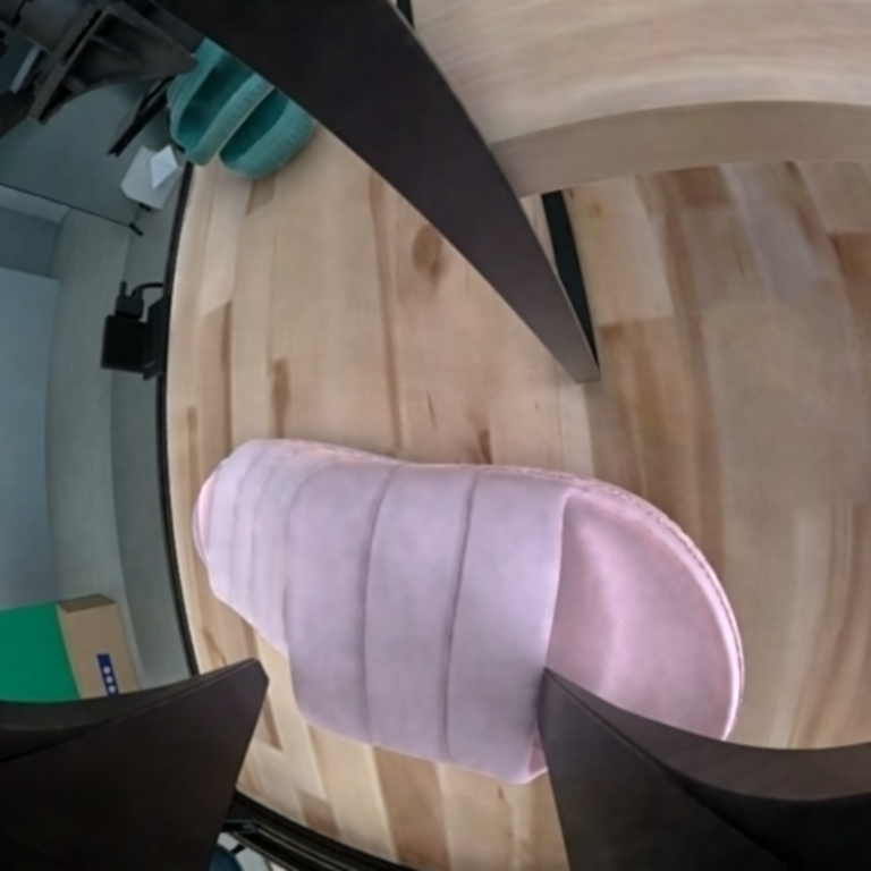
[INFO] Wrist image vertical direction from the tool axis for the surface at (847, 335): Up.
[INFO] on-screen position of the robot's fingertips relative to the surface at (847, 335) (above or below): Below.
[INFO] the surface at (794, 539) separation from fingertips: 16 centimetres.
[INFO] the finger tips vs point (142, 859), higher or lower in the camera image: Higher.
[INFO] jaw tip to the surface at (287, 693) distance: 20 centimetres.
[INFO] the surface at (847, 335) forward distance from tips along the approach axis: 6 centimetres.
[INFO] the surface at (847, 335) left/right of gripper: Right.
